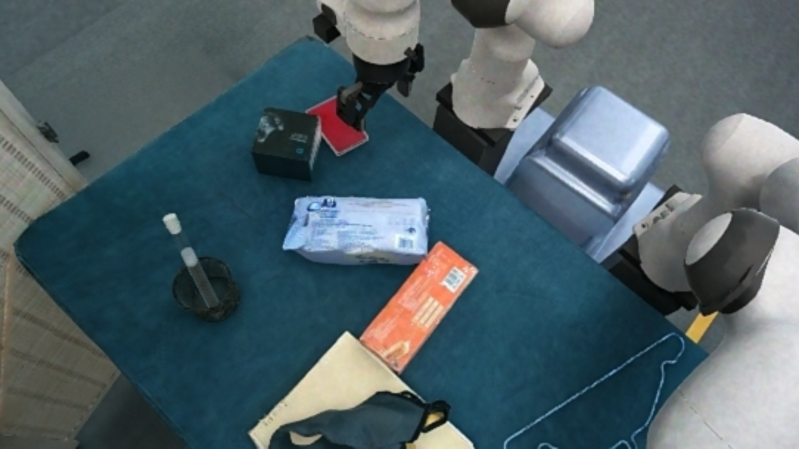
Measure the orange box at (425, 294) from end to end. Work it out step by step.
Actual size ≈ 22.7 cm
Opposite edges: (378, 357), (457, 254)
Apparent size = √((457 − 378)² + (357 − 254)²) = 130 px
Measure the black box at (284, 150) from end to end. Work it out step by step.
Actual size ≈ 12.9 cm
Opposite edges: (280, 176), (291, 110)
Apparent size = √((291 − 280)² + (176 − 110)²) = 67 px
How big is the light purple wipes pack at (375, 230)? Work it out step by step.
Actual size ≈ 24.0 cm
Opposite edges: (289, 229), (427, 231)
Apparent size = √((427 − 289)² + (231 − 229)²) = 138 px
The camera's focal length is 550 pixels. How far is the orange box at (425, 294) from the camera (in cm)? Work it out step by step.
Distance from the camera = focal length × actual size ÷ apparent size = 550 × 22.7 ÷ 130 = 96.0 cm
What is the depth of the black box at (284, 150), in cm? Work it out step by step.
Distance from the camera = focal length × actual size ÷ apparent size = 550 × 12.9 ÷ 67 = 105.9 cm
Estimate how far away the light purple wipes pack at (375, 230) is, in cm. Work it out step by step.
Distance from the camera = focal length × actual size ÷ apparent size = 550 × 24.0 ÷ 138 = 95.7 cm
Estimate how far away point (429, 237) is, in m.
1.07
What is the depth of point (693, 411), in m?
0.47
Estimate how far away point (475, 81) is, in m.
1.09
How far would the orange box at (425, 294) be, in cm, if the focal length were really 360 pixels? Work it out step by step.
Distance from the camera = focal length × actual size ÷ apparent size = 360 × 22.7 ÷ 130 = 62.9 cm
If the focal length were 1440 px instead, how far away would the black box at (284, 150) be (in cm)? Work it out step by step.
Distance from the camera = focal length × actual size ÷ apparent size = 1440 × 12.9 ÷ 67 = 277.3 cm
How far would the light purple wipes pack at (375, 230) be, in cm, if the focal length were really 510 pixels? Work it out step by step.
Distance from the camera = focal length × actual size ÷ apparent size = 510 × 24.0 ÷ 138 = 88.7 cm
